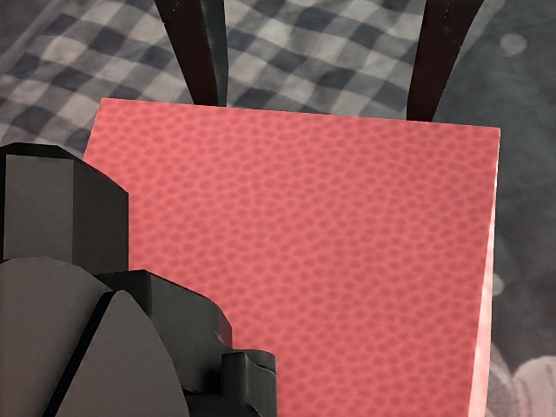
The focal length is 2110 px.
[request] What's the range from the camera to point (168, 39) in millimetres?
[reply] 687
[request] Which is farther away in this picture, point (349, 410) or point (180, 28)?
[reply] point (180, 28)
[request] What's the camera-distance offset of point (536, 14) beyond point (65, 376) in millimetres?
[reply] 428
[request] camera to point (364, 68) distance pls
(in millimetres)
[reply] 674
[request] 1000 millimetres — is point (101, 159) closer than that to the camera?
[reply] yes
